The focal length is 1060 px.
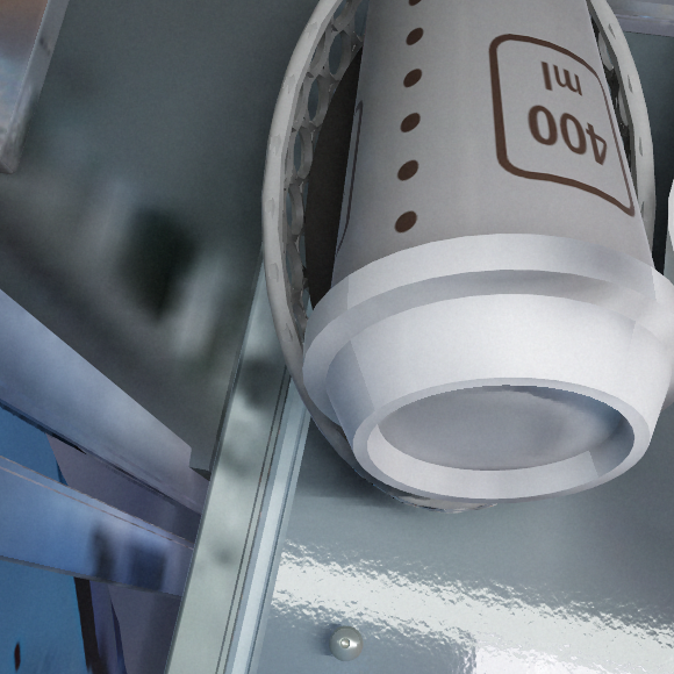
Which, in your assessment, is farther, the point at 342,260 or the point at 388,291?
the point at 342,260

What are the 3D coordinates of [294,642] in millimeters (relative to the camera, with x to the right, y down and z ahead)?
(-12, 88, 306)

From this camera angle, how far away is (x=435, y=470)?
9.38 inches

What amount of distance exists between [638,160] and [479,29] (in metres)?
0.07

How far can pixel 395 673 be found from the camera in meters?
0.30

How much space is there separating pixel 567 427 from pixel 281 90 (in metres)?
0.13

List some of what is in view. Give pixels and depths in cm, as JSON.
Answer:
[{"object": "lidded cup", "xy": [465, 219], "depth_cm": 20.3}]

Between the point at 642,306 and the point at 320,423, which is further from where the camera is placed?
the point at 320,423

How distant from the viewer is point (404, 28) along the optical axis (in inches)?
9.66

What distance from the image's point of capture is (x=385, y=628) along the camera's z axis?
305mm

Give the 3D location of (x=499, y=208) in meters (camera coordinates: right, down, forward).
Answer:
(0.031, -0.025, 0.203)

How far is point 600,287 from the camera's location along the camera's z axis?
192mm

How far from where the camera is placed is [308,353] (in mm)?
217

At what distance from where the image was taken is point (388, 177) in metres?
0.22

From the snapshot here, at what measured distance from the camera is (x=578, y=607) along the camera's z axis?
0.30 meters

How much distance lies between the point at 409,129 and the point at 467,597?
0.479ft

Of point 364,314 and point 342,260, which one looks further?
point 342,260

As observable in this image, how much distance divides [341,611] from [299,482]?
0.04 meters
